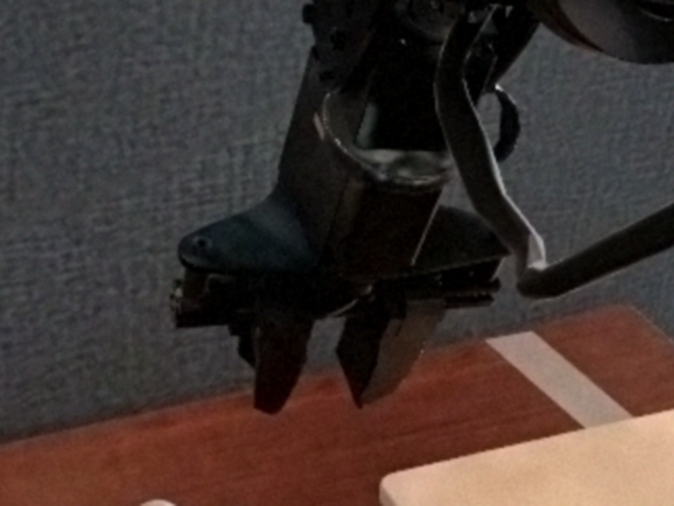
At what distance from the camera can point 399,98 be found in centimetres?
30.0

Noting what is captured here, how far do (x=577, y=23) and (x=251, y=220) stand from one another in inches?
6.21

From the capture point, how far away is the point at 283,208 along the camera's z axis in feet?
1.167

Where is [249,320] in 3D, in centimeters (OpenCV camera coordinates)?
(-2.5, 1.9, 35.6)

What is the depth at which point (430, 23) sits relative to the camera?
11.62 inches

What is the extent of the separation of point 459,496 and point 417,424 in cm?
19.0

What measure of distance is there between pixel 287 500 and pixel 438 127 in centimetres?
26.7

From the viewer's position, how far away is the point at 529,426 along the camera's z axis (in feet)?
1.944

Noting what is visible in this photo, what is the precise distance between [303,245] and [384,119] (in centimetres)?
5.7

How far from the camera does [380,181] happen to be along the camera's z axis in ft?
1.020

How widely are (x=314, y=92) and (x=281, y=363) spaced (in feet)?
0.261

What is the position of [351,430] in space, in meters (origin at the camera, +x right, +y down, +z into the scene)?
(0.007, 0.082, 0.579)

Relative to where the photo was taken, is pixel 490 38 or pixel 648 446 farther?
pixel 648 446

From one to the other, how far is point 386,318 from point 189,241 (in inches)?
2.53

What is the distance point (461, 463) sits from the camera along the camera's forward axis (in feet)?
1.347

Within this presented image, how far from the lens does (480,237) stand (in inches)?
14.44

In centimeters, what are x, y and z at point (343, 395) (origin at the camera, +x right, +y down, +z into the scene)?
(0.3, 6.8, 60.1)

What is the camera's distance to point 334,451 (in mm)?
565

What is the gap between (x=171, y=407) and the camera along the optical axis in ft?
1.909
